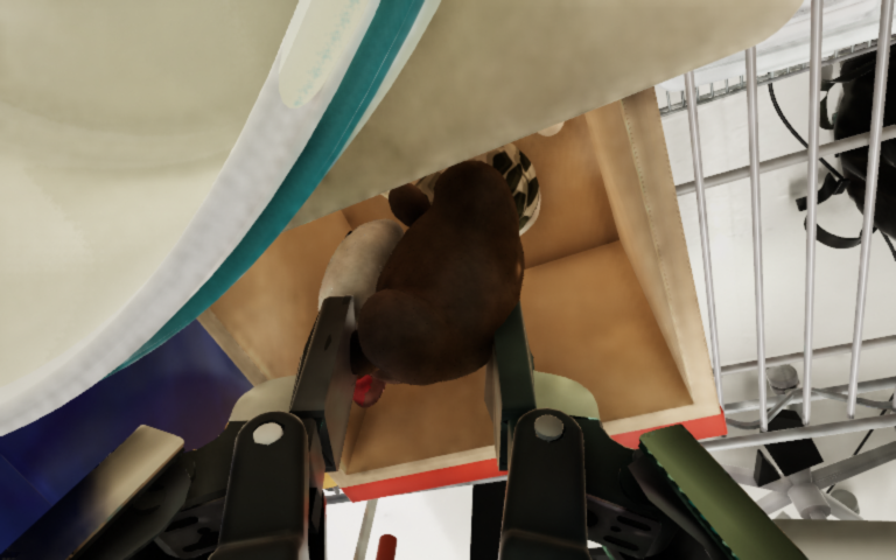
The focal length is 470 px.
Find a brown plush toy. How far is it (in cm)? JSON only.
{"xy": [439, 275], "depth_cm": 10.5}
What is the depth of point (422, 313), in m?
0.095
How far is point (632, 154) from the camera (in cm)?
8.8
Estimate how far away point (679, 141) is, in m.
0.878
